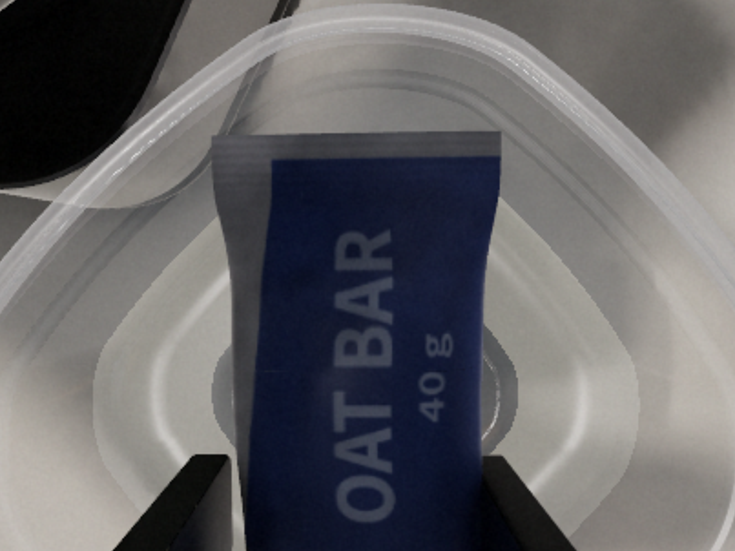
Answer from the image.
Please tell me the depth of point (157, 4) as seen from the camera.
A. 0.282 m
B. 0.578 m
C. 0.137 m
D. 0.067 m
D
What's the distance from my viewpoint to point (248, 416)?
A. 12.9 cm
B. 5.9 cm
B
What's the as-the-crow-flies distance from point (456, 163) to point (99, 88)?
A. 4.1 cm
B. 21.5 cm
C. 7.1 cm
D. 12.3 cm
C
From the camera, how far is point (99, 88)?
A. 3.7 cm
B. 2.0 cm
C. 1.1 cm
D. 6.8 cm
D
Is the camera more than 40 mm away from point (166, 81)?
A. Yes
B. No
A
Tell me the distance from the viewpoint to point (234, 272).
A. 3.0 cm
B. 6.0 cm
B
